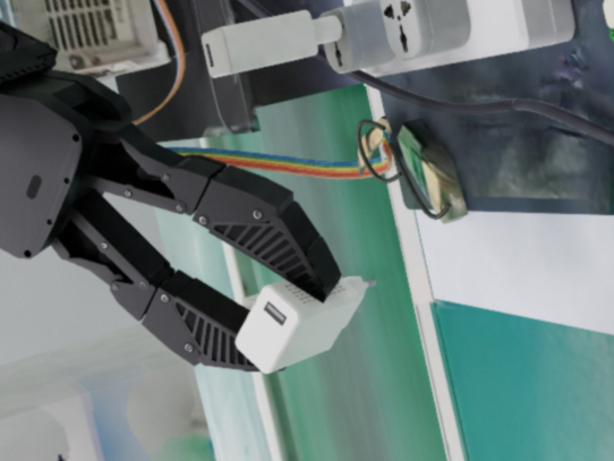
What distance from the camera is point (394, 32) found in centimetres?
58.0

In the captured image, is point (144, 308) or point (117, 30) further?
point (117, 30)

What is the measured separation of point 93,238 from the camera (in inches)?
22.16

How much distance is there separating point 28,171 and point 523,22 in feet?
0.80

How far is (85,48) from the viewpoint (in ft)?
2.63

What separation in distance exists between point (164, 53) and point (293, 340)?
0.34m

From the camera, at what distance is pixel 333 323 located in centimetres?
55.7

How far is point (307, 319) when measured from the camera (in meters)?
0.53

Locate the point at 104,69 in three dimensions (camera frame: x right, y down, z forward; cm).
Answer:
(-14.0, -11.1, 79.3)

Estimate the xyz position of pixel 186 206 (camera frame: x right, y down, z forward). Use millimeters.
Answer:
(-57, -11, 542)

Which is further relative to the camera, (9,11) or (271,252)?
(9,11)

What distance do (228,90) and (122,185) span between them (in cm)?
23.4

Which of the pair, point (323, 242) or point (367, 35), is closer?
point (323, 242)

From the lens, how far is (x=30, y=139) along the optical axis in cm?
53.8

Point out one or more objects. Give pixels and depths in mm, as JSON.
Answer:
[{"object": "electronic component", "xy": [436, 165], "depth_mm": 679}, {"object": "white charger", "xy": [286, 339], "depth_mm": 527}, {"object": "socket adapter", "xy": [417, 34], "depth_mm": 559}]

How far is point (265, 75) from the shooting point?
75.0 centimetres

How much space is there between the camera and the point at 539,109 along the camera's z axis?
1.820 feet

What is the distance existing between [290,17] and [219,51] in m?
0.04
